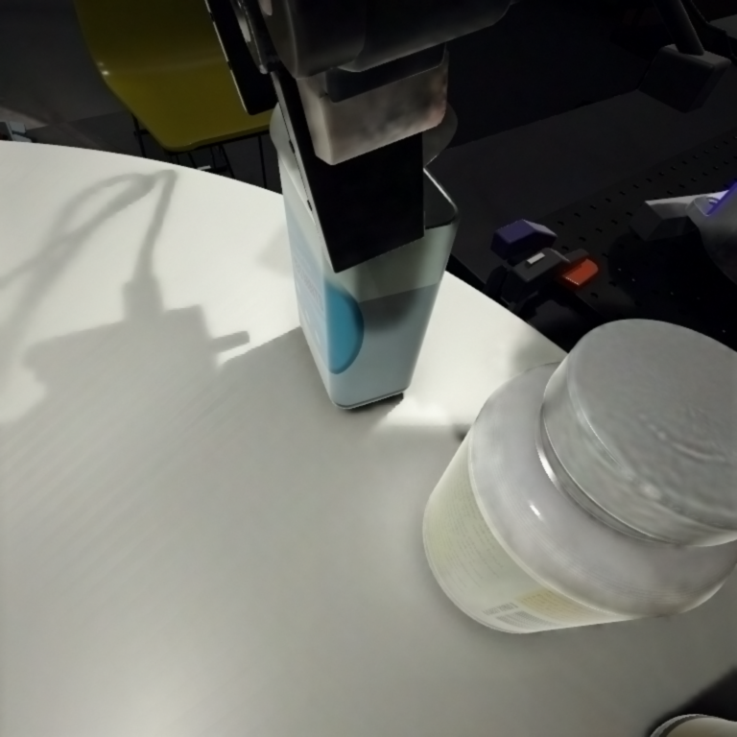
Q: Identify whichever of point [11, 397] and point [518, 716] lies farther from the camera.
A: Point [11, 397]
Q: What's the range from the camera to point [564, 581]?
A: 7.4 centimetres
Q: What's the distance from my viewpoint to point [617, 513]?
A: 6.5 centimetres
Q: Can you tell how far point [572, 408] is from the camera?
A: 6.6 centimetres
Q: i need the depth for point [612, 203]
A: 40.3 centimetres
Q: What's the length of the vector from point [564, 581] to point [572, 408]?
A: 3.3 centimetres
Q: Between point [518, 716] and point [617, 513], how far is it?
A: 9.4 centimetres
